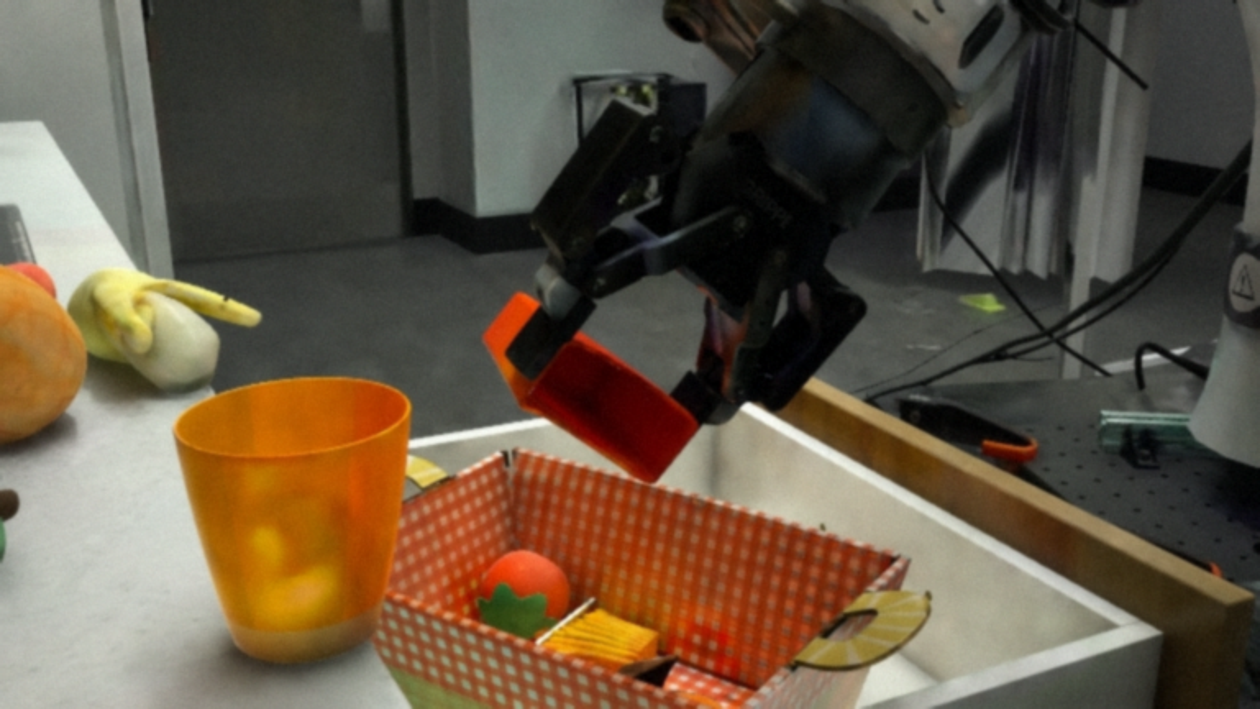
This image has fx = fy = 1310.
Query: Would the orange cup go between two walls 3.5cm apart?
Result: No.
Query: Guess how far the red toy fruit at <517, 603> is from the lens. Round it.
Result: Approximately 74cm.
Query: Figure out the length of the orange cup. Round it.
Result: Approximately 10cm.
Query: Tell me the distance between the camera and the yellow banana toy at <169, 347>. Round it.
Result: Approximately 71cm.
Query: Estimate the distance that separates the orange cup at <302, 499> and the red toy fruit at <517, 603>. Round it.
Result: Approximately 34cm.
